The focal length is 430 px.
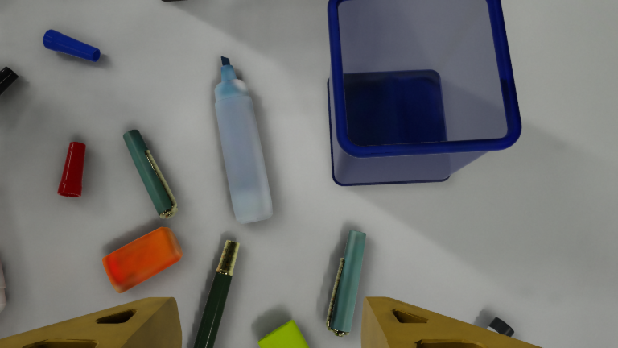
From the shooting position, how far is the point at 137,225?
0.280m

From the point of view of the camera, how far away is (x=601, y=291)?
270mm

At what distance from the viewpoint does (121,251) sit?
264 mm

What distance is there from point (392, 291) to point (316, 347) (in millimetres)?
58

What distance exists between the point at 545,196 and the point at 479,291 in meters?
0.077

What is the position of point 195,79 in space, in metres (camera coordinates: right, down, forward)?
(-0.080, -0.067, 0.302)

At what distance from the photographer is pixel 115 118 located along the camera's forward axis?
0.971 ft

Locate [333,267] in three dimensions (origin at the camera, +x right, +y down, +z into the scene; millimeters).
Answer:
(16, 60, 274)

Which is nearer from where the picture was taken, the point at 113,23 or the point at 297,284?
the point at 297,284

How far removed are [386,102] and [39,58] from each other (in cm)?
24.8

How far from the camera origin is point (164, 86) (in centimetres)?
30.1

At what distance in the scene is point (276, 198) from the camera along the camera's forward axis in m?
0.283

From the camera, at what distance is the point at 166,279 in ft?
0.895

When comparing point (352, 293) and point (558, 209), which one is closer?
point (352, 293)

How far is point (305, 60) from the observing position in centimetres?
30.4

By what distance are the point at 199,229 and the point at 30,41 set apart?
0.186 m

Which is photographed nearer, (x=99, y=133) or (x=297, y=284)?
(x=297, y=284)
